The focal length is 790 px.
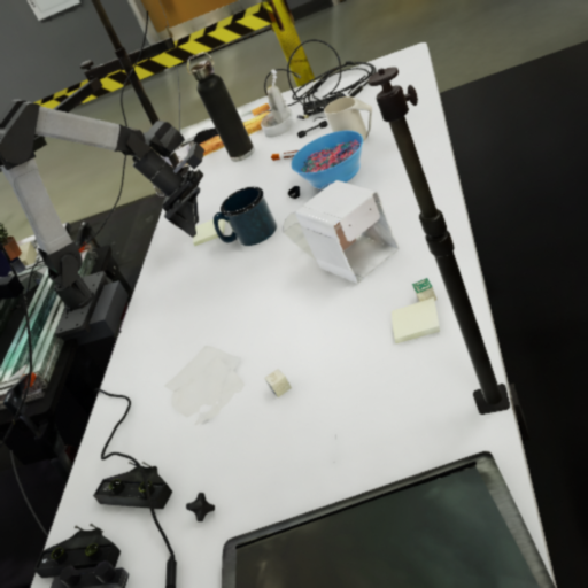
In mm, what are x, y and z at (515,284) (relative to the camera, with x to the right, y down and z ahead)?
(705, -31, 2529)

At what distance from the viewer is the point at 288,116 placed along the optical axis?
7.156 ft

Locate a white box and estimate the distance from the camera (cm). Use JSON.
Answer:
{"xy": [349, 237], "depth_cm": 144.6}

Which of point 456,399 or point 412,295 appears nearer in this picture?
point 456,399

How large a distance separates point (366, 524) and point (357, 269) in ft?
1.998

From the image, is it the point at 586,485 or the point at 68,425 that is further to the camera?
the point at 68,425

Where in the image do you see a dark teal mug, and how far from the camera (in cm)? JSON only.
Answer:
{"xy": [257, 226], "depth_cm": 173.2}

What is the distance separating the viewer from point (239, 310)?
158.1 cm

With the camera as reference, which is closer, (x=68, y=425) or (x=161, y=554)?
(x=161, y=554)

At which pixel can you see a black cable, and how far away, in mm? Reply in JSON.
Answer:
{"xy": [170, 569], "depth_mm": 1114}

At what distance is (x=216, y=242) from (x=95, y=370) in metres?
0.427

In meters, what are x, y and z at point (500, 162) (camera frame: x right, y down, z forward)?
(0.810, -0.517, 3.120)

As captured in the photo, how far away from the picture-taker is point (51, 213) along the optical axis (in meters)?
1.631

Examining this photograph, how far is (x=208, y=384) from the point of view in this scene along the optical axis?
142.6 cm

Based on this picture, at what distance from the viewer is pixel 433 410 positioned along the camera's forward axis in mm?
1177

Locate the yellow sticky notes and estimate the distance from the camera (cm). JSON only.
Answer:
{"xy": [423, 317], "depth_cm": 133.2}

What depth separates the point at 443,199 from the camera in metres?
1.609

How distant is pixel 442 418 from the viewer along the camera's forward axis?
1.158m

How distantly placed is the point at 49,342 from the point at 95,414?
0.253 metres

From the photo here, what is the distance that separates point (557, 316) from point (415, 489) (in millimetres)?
1462

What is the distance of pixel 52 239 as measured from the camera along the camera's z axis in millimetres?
1642
